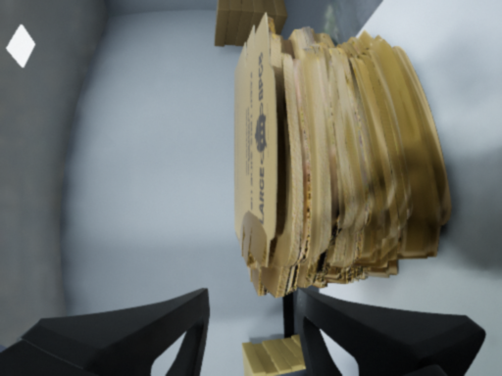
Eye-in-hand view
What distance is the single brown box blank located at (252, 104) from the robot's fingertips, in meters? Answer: around 0.178 m
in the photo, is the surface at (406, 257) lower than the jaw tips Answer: no
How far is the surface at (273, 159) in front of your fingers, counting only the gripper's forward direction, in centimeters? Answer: around 6.4 cm
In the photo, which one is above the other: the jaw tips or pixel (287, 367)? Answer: the jaw tips
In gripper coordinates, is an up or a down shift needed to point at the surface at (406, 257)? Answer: down
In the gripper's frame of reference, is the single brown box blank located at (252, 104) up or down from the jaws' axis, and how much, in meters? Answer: 0.118 m up
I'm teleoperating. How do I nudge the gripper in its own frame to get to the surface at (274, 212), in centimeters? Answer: 1.4 cm to the right, 2.8 cm up and 6.1 cm forward
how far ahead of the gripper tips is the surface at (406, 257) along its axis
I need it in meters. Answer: around 0.063 m
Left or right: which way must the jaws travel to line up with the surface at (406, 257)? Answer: right
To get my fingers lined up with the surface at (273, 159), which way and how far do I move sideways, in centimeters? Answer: 1.4 cm to the right
